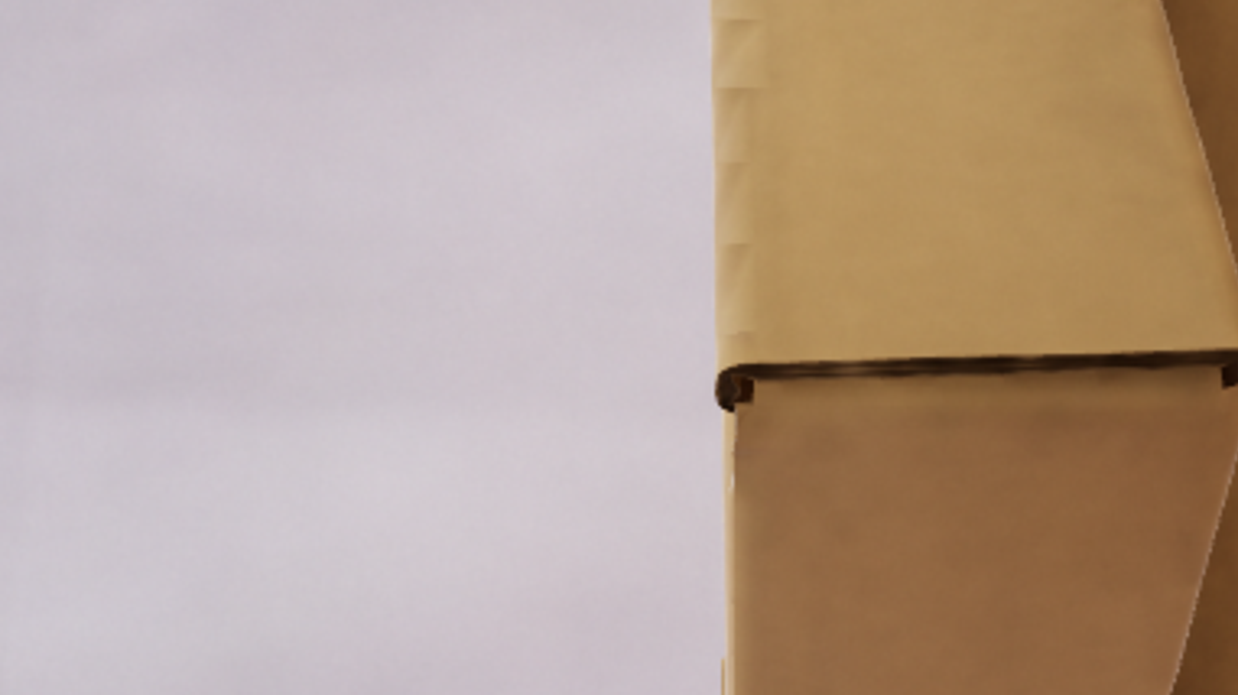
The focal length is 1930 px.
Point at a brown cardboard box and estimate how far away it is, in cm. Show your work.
Position in the image: (898, 436)
Opposite edges: (721, 505), (1224, 497)
Size in the image = sqrt((1224 - 721)**2 + (505 - 497)**2) = 503 px
True size ~ 3.0 cm
Depth = focal length * true size / size in the image = 1930 * 3.0 / 503 = 11.5 cm
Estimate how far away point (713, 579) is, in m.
0.587
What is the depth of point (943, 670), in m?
0.128
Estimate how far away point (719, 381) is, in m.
0.109
